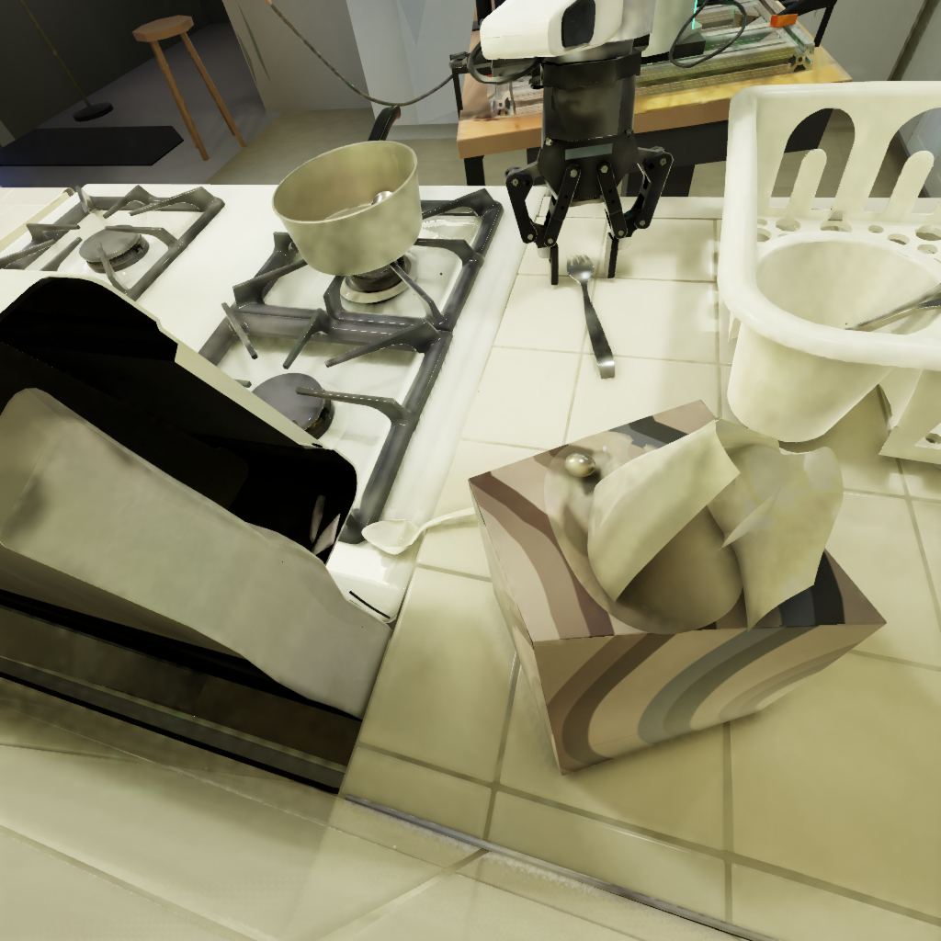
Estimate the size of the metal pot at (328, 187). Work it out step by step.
Actual size ≈ 14.4 cm
Edges: (296, 248), (417, 165)
Size in pixels = √((417 − 296)² + (248 − 165)²) = 147 px
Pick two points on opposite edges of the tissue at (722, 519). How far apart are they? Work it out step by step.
Actual size ≈ 7.3 cm
Edges: (593, 491), (826, 543)
Size in pixels = √((826 − 593)² + (543 − 491)²) = 239 px
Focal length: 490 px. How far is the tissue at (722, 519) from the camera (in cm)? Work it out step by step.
Depth = focal length × actual size / size in pixels = 490 × 7.3 / 239 = 15.0 cm
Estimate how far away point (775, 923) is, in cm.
21.2
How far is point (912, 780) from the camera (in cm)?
23.3
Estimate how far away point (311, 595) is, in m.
0.210
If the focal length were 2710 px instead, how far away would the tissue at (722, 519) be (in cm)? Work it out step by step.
Depth = focal length × actual size / size in pixels = 2710 × 7.3 / 239 = 82.8 cm
